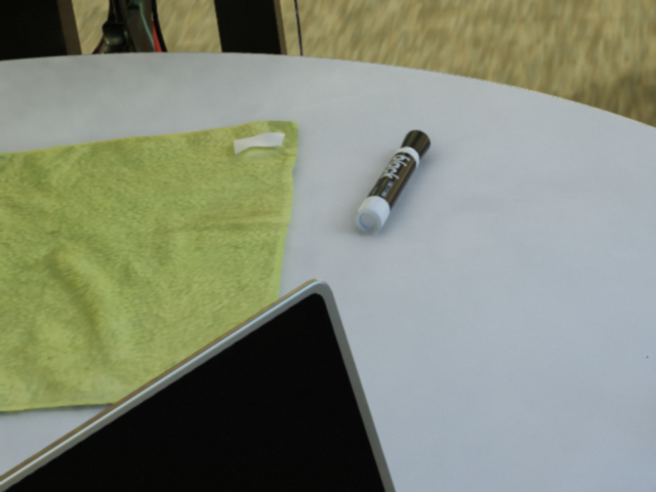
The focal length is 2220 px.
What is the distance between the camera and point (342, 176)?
4.914 ft

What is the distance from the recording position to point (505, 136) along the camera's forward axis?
59.79 inches

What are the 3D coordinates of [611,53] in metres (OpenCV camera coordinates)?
(0.433, -0.294, 3.384)

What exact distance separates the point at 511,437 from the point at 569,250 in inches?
8.15

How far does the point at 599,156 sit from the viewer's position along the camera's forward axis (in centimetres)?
147.3

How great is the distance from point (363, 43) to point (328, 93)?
1940 millimetres

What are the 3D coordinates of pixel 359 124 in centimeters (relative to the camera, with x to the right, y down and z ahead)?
(2.2, -8.6, 156.8)

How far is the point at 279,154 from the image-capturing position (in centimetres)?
153.5

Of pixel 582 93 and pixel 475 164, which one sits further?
pixel 582 93

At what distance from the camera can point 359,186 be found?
1.482m

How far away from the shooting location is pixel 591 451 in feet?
3.831

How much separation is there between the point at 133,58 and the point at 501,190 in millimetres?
404

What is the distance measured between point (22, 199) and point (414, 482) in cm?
46.8

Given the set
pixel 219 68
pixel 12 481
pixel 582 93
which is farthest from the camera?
pixel 582 93

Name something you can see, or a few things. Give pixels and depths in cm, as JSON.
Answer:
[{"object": "black dry erase marker", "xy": [375, 205], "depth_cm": 141.5}]

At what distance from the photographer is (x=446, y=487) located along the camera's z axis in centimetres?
115.6

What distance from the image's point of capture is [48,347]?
1.334 meters

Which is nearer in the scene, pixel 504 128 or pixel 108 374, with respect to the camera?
pixel 108 374
